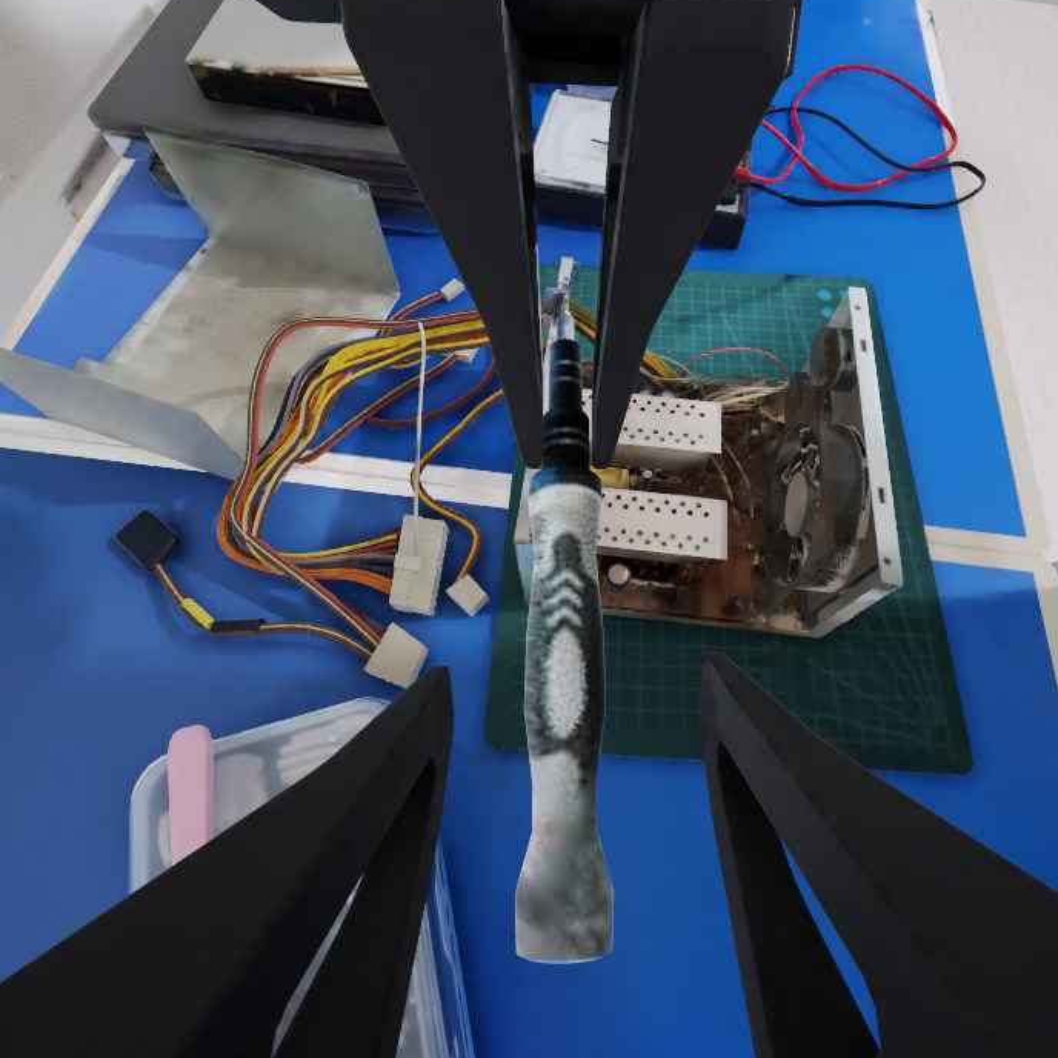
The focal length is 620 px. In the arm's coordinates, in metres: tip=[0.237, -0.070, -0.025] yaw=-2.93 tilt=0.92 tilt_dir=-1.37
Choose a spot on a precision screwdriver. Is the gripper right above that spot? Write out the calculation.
Precision screwdriver: at (565, 535)
Where the gripper would land: (575, 695)
Offset right in the picture: about -0.003 m
Offset up in the picture: about 0.028 m
Picture right, in the arm's axes = (cos(yaw), sin(yaw)) = (cos(-2.93), sin(-2.93)) = (-0.978, -0.210)
Picture up, in the arm's axes = (-sin(yaw), cos(yaw)) = (0.210, -0.978)
Move = offset right * picture right + offset up * picture up = -0.003 * (-0.978, -0.210) + 0.028 * (0.210, -0.978) = (0.009, -0.027) m
Target = tip + move = (0.237, -0.070) + (0.009, -0.027) = (0.246, -0.097) m
Distance to move = sqrt(0.009^2 + (-0.027)^2) = 0.028 m
Lined up (within 0.02 m)? 0.028 >= 0.02, so no
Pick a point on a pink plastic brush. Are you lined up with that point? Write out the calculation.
Pink plastic brush: at (188, 743)
Where the gripper would land: (575, 695)
Offset right in the picture: about -0.128 m
Offset up in the picture: about -0.001 m
Picture right, in the arm's axes = (cos(yaw), sin(yaw)) = (cos(-2.93), sin(-2.93)) = (-0.978, -0.210)
Picture up, in the arm's axes = (-sin(yaw), cos(yaw)) = (0.210, -0.978)
Move = offset right * picture right + offset up * picture up = -0.128 * (-0.978, -0.210) + (-0.001) * (0.210, -0.978) = (0.125, 0.028) m
Target = tip + move = (0.237, -0.070) + (0.125, 0.028) = (0.362, -0.042) m
Distance to move = sqrt(0.125^2 + 0.028^2) = 0.128 m
Lined up (within 0.02 m)? 0.128 >= 0.02, so no
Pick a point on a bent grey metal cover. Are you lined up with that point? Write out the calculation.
Bent grey metal cover: at (209, 342)
Where the gripper would land: (575, 695)
Offset right in the picture: about -0.212 m
Offset up in the picture: about 0.222 m
Picture right, in the arm's axes = (cos(yaw), sin(yaw)) = (cos(-2.93), sin(-2.93)) = (-0.978, -0.210)
Picture up, in the arm's axes = (-sin(yaw), cos(yaw)) = (0.210, -0.978)
Move = offset right * picture right + offset up * picture up = -0.212 * (-0.978, -0.210) + 0.222 * (0.210, -0.978) = (0.254, -0.173) m
Target = tip + move = (0.237, -0.070) + (0.254, -0.173) = (0.491, -0.243) m
Distance to move = sqrt(0.254^2 + (-0.173)^2) = 0.307 m
Lined up (within 0.02 m)? 0.307 >= 0.02, so no
